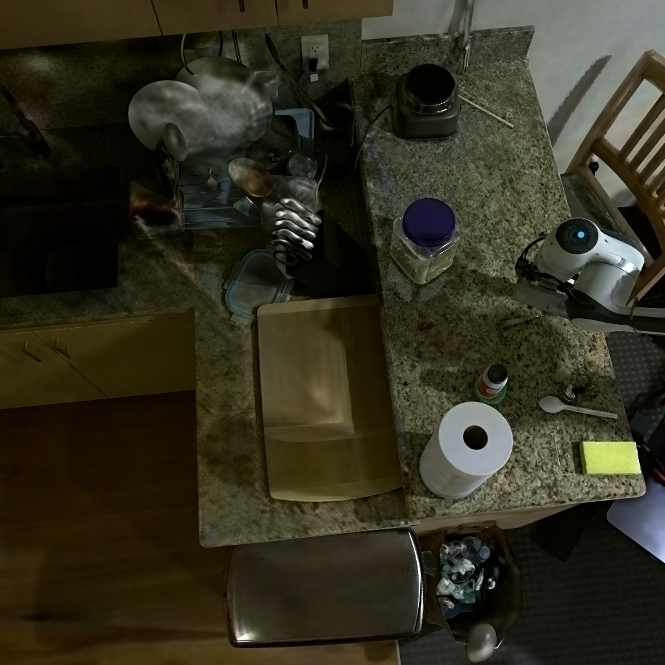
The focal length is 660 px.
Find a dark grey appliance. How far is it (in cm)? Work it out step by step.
Location: (426, 117)
Opposite edges: (424, 64), (428, 139)
Apparent size = √((428 - 424)² + (139 - 64)²) = 75 px
Physical size ≈ 18.4 cm
Depth = focal length · physical size / apparent size = 660 · 18.4 / 75 = 161.9 cm
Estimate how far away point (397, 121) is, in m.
1.70
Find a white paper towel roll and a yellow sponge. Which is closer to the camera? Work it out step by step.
White paper towel roll: pixel (447, 454), depth ≈ 113.1 cm
Yellow sponge: pixel (624, 451), depth ≈ 139.1 cm
Compare the depths: 113.1 < 139.1
Closer to the camera: white paper towel roll
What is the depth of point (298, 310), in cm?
164.3
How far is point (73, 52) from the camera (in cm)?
164.0
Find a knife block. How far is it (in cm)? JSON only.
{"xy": [327, 271], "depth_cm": 154.1}
